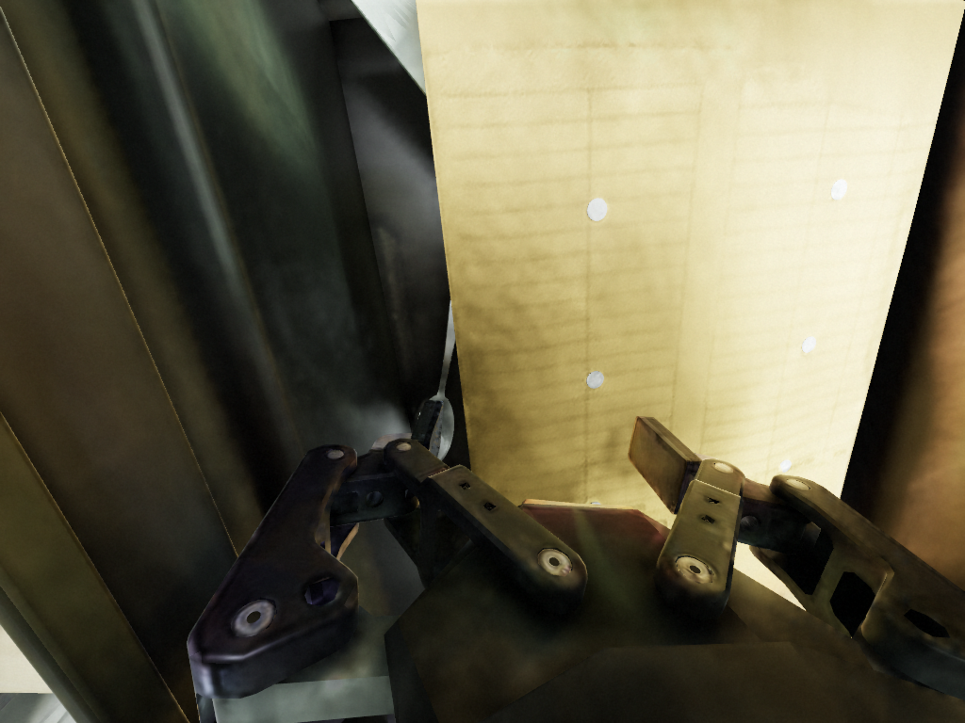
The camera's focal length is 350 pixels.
What is the forward (approach-axis) distance from the jaw tips to the spot at pixel (835, 256), in centimeters? A rough figure will do.
Along the tool axis, the spot at pixel (835, 256) sits beyond the tool tip by 3 centimetres.

How far in front of the end effector tip, along its axis, is the spot at pixel (867, 254), in centimeters? A rough figure will do.
Looking down the gripper's axis, the fingertips are behind the spot at pixel (867, 254) by 3 centimetres.

If the end effector should aim straight at the spot at pixel (867, 254), what in-plane move is needed, in centimeters? A rough figure will do.
In the wrist camera view, aligning the jaws with the spot at pixel (867, 254) takes a move of 17 centimetres to the right and 7 centimetres up.

Determine the left-right offset of the spot at pixel (835, 256) from the fingertips. (in centimeters) A rough figure will do.
Centering the tool tip on the spot at pixel (835, 256) calls for a sideways translation of 15 centimetres to the right.

Up or down, and how much, to bring the fingers in line with the spot at pixel (835, 256) in the wrist camera picture, in centimeters? A rough figure will do.
In the gripper's frame, the spot at pixel (835, 256) sits relative to its pointing line, up or down, at 7 centimetres up.

